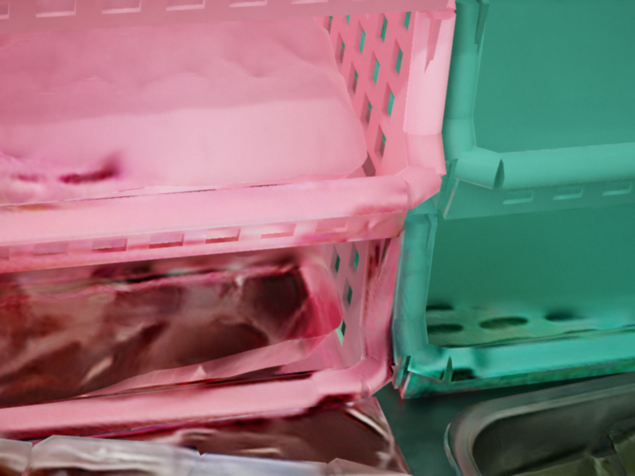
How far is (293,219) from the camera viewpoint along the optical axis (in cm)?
77.5

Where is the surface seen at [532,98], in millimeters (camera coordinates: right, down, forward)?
(116, -75, 927)

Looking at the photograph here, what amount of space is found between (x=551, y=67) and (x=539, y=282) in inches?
5.47

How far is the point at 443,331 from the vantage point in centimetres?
97.8

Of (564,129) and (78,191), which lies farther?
(564,129)

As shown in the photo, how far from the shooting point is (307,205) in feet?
2.534

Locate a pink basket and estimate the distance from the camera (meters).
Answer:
[108,225], 0.748 meters

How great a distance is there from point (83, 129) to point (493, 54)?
0.271 meters

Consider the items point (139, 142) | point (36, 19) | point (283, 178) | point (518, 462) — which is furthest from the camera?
point (518, 462)

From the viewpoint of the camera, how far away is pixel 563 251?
3.416 ft

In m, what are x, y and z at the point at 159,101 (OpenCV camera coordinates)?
(-0.073, -0.063, 0.793)

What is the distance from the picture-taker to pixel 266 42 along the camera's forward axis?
82.9cm

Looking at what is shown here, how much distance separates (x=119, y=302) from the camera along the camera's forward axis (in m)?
0.866

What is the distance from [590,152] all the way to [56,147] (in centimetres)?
25.1

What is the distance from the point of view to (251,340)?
88.1 cm

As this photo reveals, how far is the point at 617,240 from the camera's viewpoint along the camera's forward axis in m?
1.055

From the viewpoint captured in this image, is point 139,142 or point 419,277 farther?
point 419,277

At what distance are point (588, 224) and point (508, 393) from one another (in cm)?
15.7
